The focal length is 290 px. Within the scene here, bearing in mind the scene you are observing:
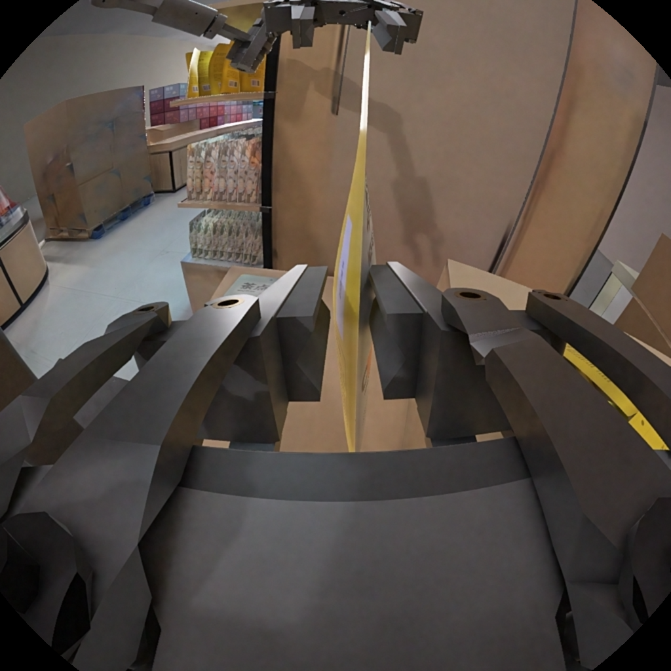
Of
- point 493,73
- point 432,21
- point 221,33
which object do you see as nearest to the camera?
point 221,33

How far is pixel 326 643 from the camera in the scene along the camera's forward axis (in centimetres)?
0.9

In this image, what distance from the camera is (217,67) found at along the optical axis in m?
0.57

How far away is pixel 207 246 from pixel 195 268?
0.351 ft

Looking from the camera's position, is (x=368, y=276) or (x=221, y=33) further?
(x=221, y=33)

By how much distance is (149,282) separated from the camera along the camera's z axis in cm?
163.4

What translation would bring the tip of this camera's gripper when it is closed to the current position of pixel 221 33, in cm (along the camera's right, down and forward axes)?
(-25.4, -64.0, 23.9)

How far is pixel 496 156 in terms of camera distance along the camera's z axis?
64.4 cm

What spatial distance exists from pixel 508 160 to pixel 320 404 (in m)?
0.84

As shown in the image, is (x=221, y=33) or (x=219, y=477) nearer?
(x=219, y=477)

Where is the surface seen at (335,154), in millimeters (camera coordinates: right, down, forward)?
(-1, -525, 735)

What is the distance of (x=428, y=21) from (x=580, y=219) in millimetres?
782

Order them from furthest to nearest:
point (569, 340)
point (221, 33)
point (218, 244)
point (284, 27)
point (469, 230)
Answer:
1. point (218, 244)
2. point (469, 230)
3. point (221, 33)
4. point (284, 27)
5. point (569, 340)

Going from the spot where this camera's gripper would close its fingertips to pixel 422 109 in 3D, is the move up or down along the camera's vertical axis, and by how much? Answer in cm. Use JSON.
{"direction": "up", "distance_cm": 59.8}

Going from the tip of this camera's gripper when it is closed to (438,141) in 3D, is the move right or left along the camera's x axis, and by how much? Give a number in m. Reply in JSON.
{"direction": "right", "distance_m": 0.285}

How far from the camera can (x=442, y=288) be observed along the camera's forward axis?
42.0 cm

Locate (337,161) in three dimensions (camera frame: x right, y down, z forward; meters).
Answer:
(0.007, -0.509, 0.748)

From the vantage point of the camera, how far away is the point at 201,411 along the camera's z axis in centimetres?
2.6

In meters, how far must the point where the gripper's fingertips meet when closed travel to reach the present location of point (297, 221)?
0.88

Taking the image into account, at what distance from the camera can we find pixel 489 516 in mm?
16

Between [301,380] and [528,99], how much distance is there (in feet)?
3.18

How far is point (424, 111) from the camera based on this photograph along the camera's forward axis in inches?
23.69

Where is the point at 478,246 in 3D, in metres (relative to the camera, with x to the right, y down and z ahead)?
(0.478, -0.299, 0.860)

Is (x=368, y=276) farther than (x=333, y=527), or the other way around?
(x=368, y=276)

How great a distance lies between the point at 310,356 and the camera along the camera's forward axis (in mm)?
71

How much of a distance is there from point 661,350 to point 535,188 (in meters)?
0.64
